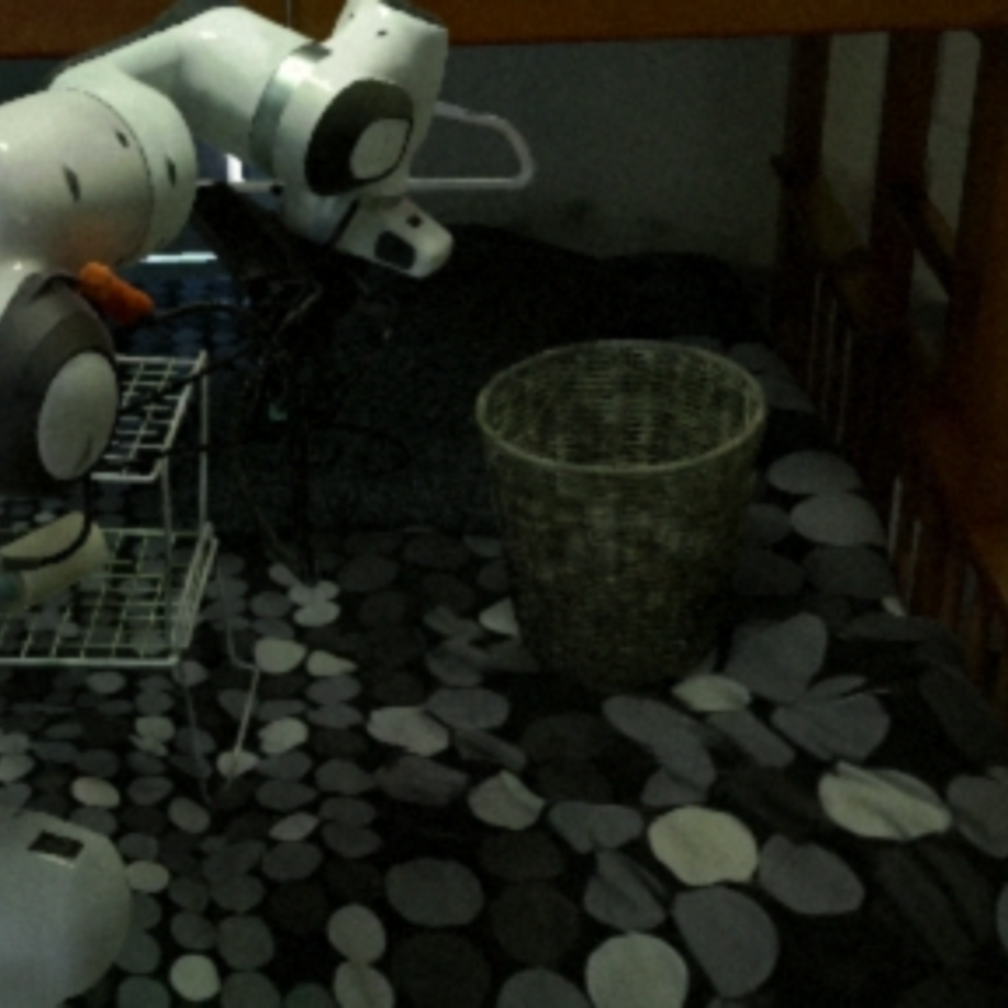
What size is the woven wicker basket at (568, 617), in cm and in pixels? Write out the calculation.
True span ≈ 36.4 cm
Edges: (621, 340), (621, 685)
Span in the image = 685 − 340 = 345 px
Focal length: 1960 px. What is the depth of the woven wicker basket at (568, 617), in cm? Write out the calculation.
Depth = focal length × true span ÷ span in the image = 1960 × 36.4 ÷ 345 = 206.8 cm
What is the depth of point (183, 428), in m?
2.521
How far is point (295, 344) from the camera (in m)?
1.486
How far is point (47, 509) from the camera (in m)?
2.351
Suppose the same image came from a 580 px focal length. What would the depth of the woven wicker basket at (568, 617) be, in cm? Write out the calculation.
Depth = focal length × true span ÷ span in the image = 580 × 36.4 ÷ 345 = 61.2 cm
